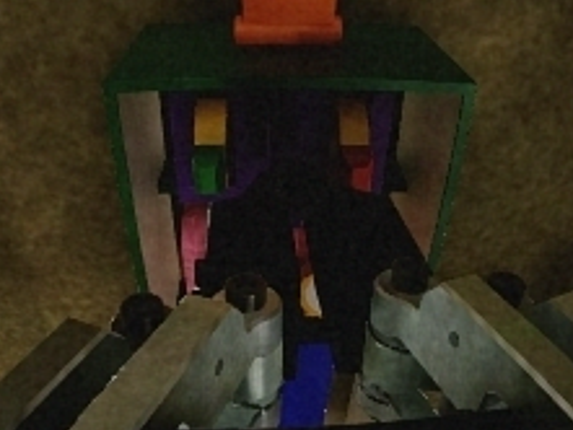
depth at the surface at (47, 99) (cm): 16.7
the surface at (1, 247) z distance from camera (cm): 20.4
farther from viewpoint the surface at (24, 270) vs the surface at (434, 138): surface at (24, 270)
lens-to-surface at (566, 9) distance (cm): 15.6
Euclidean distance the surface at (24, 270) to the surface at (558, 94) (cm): 23.4
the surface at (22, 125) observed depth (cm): 17.2
